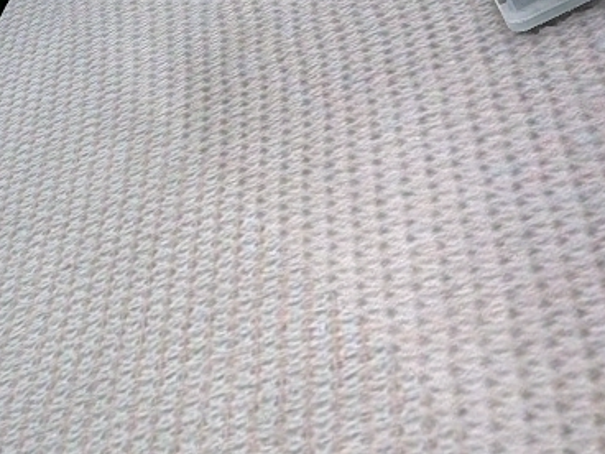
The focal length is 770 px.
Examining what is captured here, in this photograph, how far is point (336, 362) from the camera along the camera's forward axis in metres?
0.302

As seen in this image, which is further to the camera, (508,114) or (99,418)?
(99,418)

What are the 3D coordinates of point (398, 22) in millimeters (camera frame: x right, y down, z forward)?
(49, -105, 394)

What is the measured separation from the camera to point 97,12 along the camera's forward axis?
549 millimetres

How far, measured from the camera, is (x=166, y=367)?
1.128 feet

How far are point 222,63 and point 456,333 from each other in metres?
0.234

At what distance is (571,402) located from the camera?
9.73 inches

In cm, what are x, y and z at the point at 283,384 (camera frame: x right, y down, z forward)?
(-0.7, 6.1, 30.9)

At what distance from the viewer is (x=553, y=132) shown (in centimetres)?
30.9

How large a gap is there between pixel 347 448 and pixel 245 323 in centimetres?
7.8

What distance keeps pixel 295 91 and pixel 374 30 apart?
0.052 meters

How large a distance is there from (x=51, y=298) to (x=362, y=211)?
169 mm

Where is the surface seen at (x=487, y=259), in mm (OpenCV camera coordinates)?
(71, 12, 293)

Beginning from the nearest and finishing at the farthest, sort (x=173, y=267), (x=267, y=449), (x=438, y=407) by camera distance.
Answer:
(x=438, y=407) < (x=267, y=449) < (x=173, y=267)

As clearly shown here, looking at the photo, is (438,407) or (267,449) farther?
(267,449)

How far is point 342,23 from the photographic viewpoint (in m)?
0.416

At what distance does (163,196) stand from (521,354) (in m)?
0.213

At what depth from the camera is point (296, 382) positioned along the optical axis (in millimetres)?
306

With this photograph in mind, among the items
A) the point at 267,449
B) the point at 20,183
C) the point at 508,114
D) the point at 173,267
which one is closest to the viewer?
the point at 267,449

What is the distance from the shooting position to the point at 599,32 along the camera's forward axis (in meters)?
0.326

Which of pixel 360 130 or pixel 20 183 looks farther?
pixel 20 183

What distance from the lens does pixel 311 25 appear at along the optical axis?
42.8 cm
